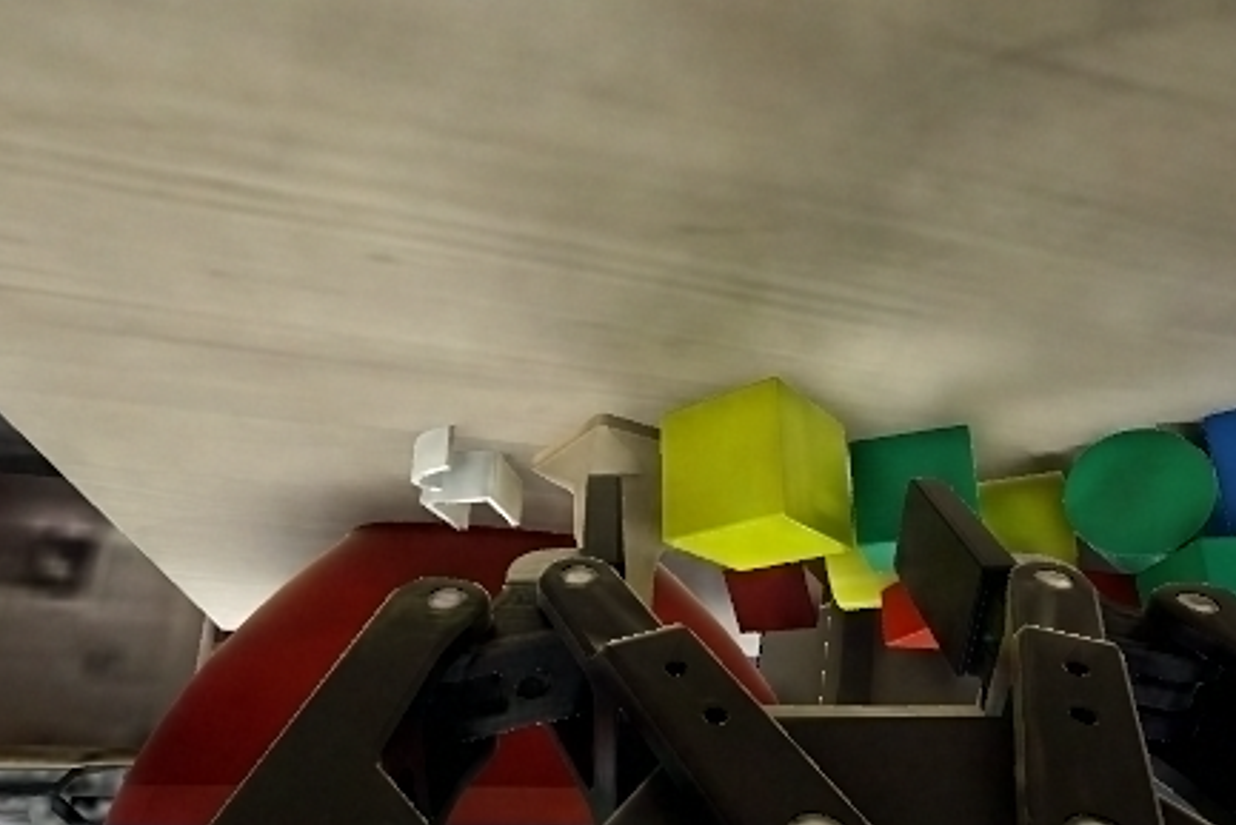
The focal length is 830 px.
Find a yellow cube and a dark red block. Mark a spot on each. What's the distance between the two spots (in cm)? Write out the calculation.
Yellow cube: at (789, 498), depth: about 15.5 cm
Dark red block: at (763, 600), depth: about 30.4 cm
Offset across the image: about 4.1 cm
Depth offset = 30.4 - 15.5 = 14.9 cm
Distance = sqrt(offset across the image^2 + depth offset^2) = sqrt(4.1^2 + 14.9^2) = 15.5 cm
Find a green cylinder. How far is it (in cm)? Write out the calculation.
Position in the image: (1146, 495)
Edges: (1116, 434), (1166, 556)
Apparent span = sqrt((1166 - 1116)^2 + (556 - 434)^2) = 132 px
Physical span: about 2.9 cm
Distance from the camera = focal length * physical span / apparent span = 830 * 2.9 / 132 = 18.2 cm
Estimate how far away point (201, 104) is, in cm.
9.9
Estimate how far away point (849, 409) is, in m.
0.178
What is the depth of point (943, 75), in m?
0.095
